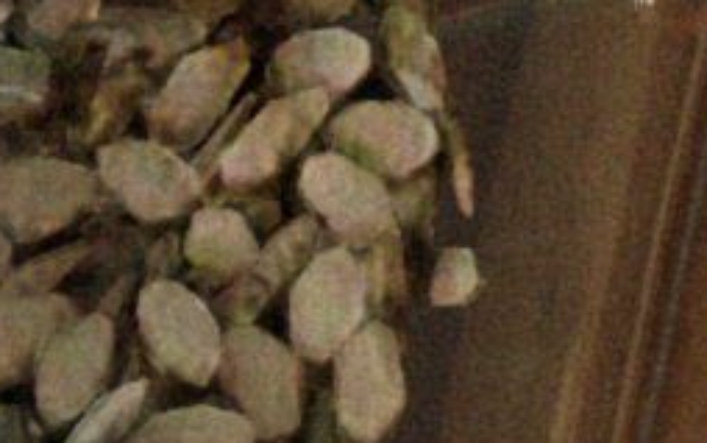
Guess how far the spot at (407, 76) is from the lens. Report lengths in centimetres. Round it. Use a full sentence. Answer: The spot at (407, 76) has a depth from the camera of 49 cm.
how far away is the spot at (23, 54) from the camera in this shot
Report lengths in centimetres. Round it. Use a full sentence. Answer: From where the picture was taken, the spot at (23, 54) is about 47 cm away.
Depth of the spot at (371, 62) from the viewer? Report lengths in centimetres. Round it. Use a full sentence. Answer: Looking through the camera, the spot at (371, 62) is about 49 cm away.
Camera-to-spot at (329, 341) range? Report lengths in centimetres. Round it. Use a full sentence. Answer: The distance between the camera and the spot at (329, 341) comes out to 48 cm.
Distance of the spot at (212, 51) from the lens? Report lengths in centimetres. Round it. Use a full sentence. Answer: The picture puts the spot at (212, 51) at a depth of 47 cm.
